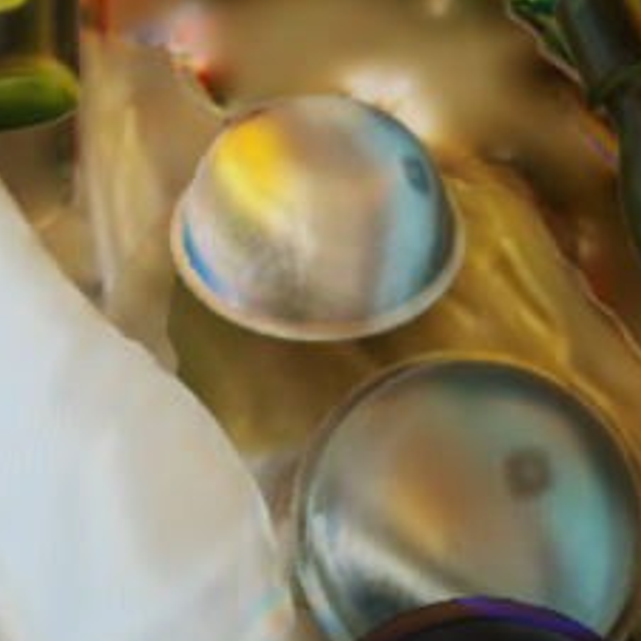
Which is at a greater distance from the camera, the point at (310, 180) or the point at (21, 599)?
point at (310, 180)

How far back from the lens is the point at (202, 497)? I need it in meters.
0.098

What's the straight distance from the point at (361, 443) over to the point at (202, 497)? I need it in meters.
0.025

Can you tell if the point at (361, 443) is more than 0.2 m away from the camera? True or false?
False.

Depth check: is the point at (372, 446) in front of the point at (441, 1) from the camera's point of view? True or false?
True.

